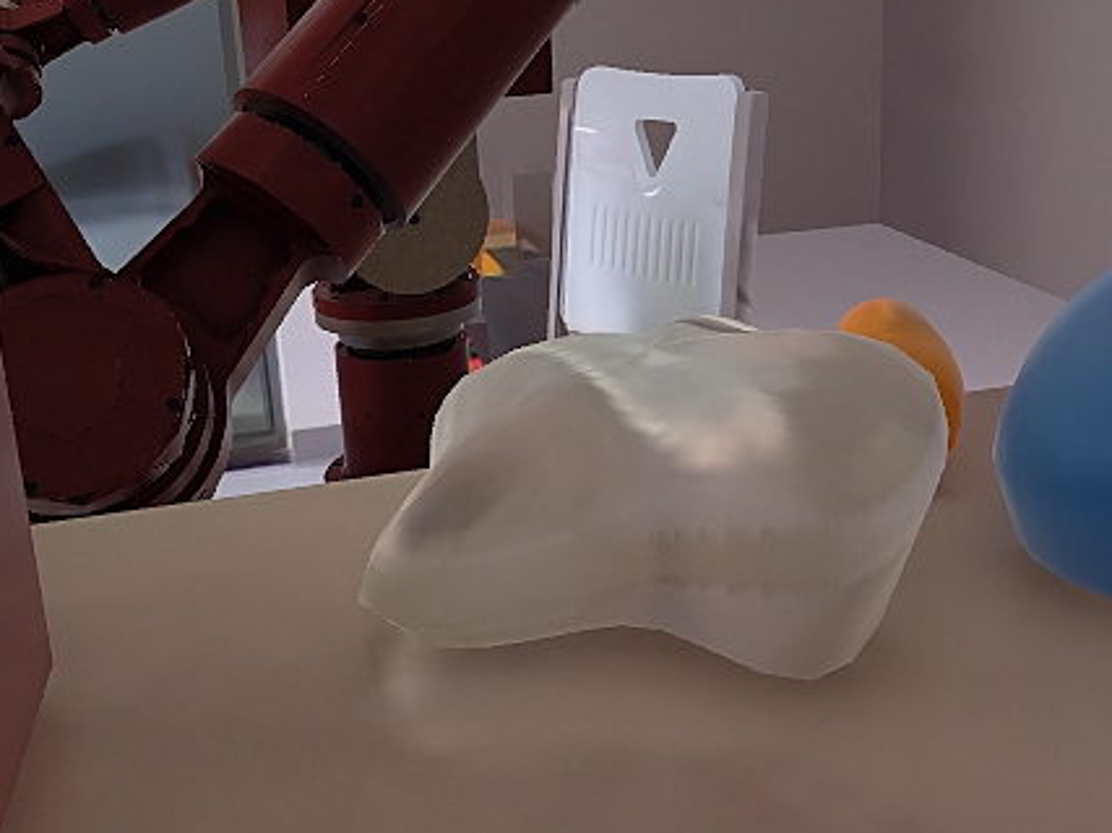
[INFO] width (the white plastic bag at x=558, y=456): 3.1 inches.
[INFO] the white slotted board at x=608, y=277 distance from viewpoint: 70.9 inches.
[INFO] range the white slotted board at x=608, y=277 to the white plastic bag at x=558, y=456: 63.1 inches.
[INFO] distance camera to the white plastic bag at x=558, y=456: 7.8 inches.
